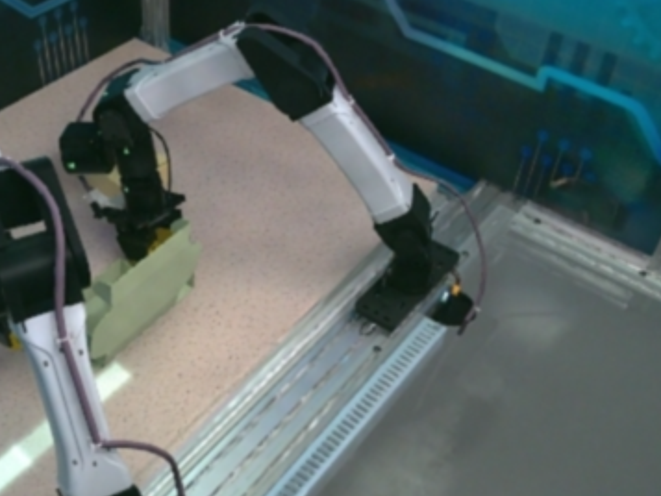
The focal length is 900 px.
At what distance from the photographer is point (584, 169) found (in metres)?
1.45

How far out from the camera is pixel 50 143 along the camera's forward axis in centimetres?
152.3

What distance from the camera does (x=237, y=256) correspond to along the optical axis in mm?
1365

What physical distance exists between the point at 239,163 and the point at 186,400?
20.13 inches

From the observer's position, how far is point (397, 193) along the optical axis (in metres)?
1.20

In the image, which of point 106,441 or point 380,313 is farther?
point 380,313

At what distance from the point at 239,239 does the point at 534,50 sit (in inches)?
20.90

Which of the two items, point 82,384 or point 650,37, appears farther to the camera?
point 650,37

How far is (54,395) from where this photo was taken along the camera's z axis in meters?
0.81

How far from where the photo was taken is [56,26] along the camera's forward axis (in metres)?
1.61

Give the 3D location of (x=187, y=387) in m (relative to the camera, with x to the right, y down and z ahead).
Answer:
(-0.187, 0.184, 1.170)

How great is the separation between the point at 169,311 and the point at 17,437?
0.28 metres

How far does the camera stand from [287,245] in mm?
1396

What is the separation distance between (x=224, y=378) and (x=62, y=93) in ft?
2.38

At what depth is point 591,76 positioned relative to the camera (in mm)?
1363

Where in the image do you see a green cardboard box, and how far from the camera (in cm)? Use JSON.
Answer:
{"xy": [136, 306], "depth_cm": 113.7}

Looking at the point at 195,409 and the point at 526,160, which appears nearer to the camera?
the point at 195,409

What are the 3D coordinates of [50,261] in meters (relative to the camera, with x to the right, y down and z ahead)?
(-0.246, 0.012, 0.782)
